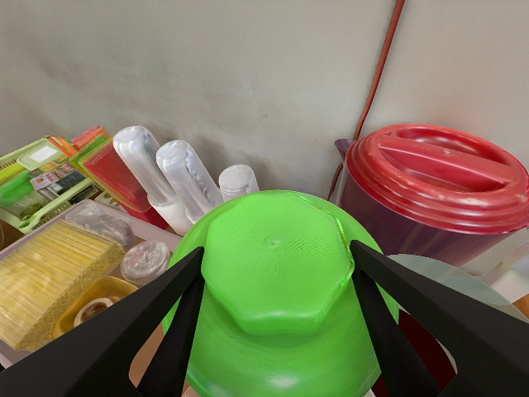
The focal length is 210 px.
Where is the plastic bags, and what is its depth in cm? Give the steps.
Pixel: (87, 213)
Endpoints: (74, 208), (135, 237)
Size in the image = √((135 − 74)² + (237 − 208)²) = 68 px
True size ≈ 18.1 cm
Distance from the camera = focal length × true size / size in the image = 210 × 18.1 / 68 = 55.9 cm
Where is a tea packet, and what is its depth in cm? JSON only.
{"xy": [40, 185], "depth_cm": 56.3}
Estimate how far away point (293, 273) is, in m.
0.099
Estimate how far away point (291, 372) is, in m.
0.088
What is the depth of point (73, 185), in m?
0.572
